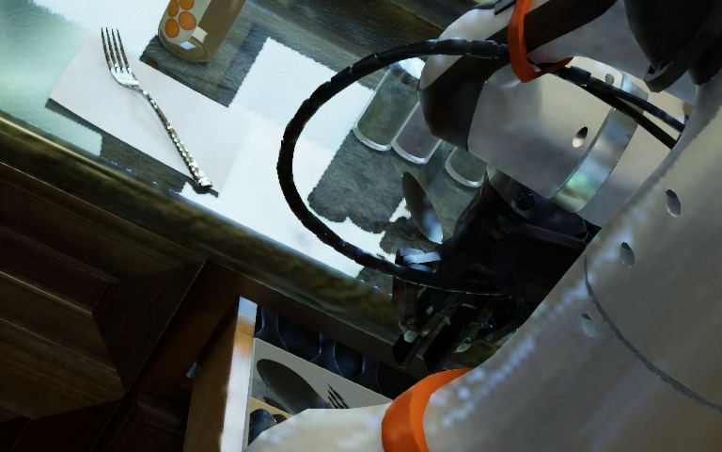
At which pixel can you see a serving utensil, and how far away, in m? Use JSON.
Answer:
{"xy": [270, 371], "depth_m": 1.475}

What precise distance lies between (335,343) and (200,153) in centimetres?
26.5

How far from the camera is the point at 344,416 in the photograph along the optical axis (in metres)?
0.81

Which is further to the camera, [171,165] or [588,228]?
[171,165]

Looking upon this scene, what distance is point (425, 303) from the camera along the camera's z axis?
1.33 m

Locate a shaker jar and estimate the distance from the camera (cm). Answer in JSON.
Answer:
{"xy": [385, 113], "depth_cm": 164.1}

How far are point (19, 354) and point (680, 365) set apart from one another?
35.64 inches

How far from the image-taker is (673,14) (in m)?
0.71

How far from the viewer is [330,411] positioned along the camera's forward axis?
0.82 meters

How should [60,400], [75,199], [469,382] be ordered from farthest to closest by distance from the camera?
1. [60,400]
2. [75,199]
3. [469,382]

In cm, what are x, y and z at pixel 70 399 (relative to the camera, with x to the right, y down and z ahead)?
(-25.6, 15.3, 151.3)

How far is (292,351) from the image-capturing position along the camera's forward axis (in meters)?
1.61

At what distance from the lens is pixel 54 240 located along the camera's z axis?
1.43m

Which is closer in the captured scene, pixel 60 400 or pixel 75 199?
pixel 75 199

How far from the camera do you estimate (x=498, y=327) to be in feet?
4.38

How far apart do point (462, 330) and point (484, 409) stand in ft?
1.88

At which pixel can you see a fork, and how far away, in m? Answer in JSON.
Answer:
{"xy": [129, 79], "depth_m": 1.510}

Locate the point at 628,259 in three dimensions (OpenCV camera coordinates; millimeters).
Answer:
(110, 14, 707)

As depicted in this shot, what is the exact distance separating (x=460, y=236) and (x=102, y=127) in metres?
0.34

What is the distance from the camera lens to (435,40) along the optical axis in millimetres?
1026
